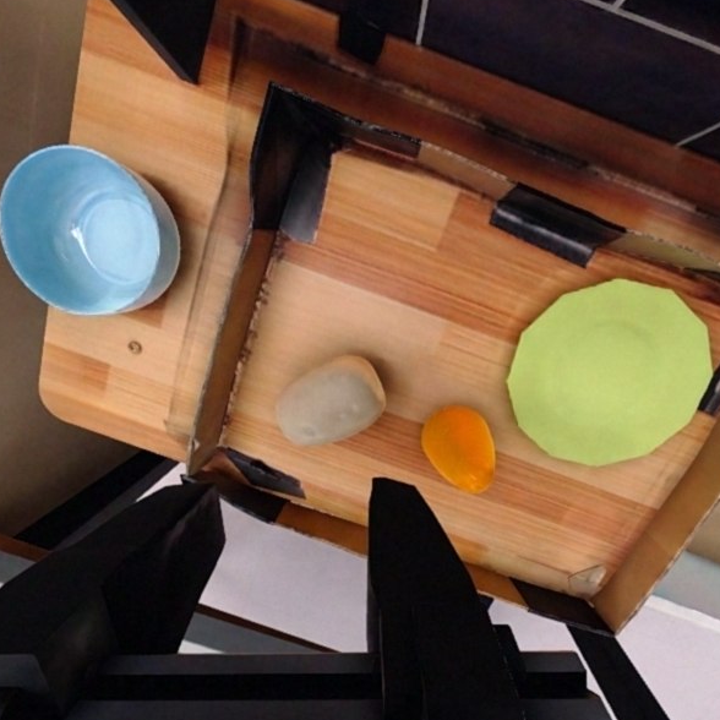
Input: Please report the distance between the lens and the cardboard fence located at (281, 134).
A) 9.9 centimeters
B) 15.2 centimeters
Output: B
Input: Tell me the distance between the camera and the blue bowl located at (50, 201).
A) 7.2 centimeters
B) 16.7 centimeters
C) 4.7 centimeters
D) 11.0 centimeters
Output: B
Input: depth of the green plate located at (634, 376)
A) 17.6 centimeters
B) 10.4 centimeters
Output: A
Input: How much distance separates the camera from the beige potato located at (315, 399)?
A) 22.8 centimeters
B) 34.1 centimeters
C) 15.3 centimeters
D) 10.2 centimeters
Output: C
